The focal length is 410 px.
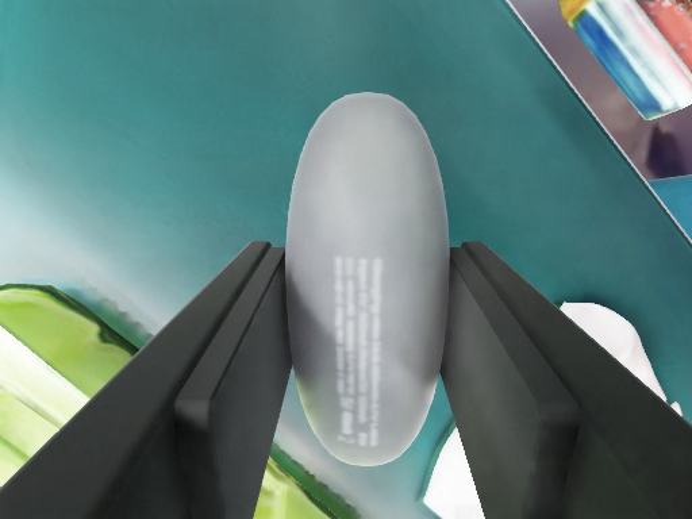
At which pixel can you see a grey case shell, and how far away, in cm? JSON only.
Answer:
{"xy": [365, 185], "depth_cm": 5.3}

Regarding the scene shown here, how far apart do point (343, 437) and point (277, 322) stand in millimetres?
23

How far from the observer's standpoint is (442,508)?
0.515 feet

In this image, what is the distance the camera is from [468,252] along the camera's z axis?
6.6cm

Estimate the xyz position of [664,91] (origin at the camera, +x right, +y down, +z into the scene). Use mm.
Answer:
(65, -34, 82)

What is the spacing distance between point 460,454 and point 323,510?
55mm

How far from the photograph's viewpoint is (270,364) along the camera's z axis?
56mm

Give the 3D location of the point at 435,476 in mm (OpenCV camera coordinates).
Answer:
(35, 84, 157)

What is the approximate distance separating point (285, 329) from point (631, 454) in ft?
0.165

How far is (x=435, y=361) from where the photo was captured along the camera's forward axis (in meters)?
0.064

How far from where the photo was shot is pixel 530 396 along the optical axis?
3.5 cm

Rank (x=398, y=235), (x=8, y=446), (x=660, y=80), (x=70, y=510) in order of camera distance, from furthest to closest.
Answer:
(x=8, y=446) > (x=660, y=80) > (x=398, y=235) > (x=70, y=510)

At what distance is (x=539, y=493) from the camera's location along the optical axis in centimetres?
3.5

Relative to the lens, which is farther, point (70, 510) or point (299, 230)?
point (299, 230)

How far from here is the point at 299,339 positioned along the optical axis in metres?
0.063

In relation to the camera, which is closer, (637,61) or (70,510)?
(70,510)

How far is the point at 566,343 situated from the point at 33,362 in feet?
0.373

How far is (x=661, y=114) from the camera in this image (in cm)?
8.7
